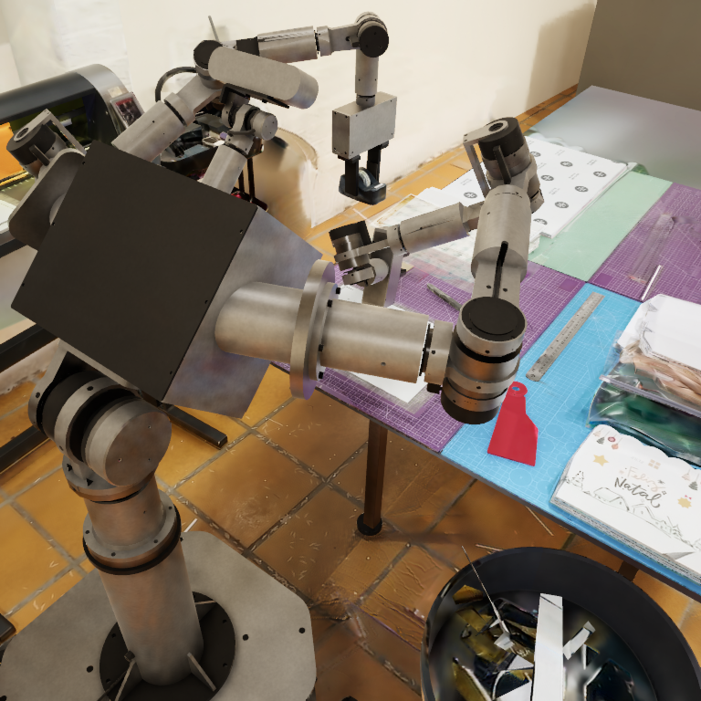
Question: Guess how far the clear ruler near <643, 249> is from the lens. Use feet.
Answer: 5.0 feet

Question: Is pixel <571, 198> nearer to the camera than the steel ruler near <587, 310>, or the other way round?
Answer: the steel ruler near <587, 310>

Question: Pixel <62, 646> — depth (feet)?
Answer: 4.3 feet

